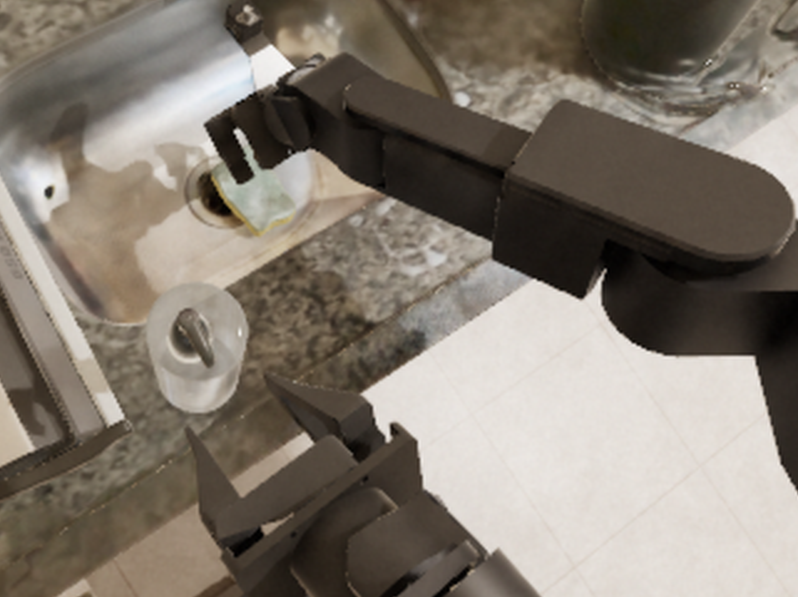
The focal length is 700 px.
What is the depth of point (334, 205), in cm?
87.3
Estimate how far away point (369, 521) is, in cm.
30.0
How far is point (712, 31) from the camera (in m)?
0.705
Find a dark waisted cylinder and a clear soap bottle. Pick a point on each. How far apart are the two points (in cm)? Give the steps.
Dark waisted cylinder: at (669, 23), depth ≈ 70.3 cm
Clear soap bottle: at (195, 376), depth ≈ 50.2 cm
Difference across the image ≈ 56.9 cm
Depth difference = 70.3 − 50.2 = 20.1 cm
Total distance = √(difference across the image² + depth difference²) = √(56.9² + 20.1²) = 60.3 cm
